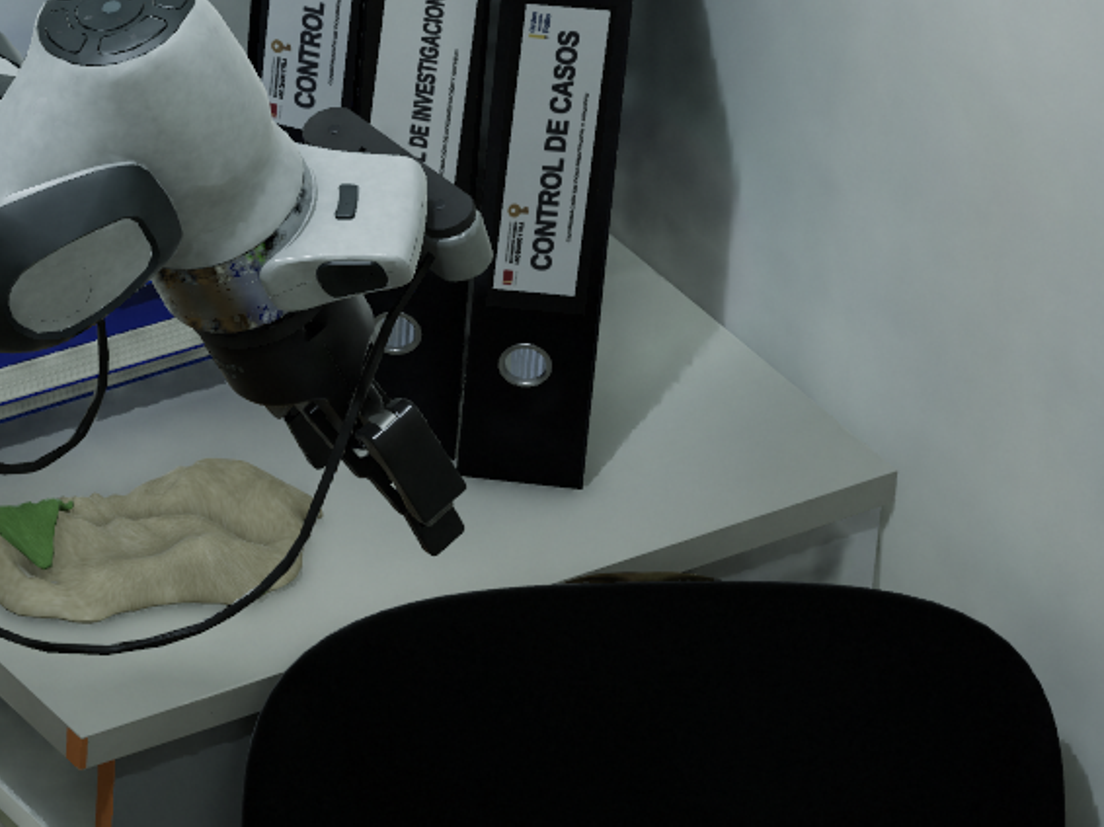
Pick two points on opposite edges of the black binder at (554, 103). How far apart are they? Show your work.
Physical size ≈ 7.3 cm
Edge pixels: (491, 97), (621, 110)
Apparent size = √((621 − 491)² + (110 − 97)²) = 131 px
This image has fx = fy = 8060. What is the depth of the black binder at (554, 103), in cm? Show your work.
Depth = focal length × physical size / apparent size = 8060 × 7.3 / 131 = 449.1 cm
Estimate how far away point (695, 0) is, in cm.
473.7
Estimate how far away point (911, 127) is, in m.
4.570
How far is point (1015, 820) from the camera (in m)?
4.486
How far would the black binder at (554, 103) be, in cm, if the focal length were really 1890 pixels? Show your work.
Depth = focal length × physical size / apparent size = 1890 × 7.3 / 131 = 105.3 cm
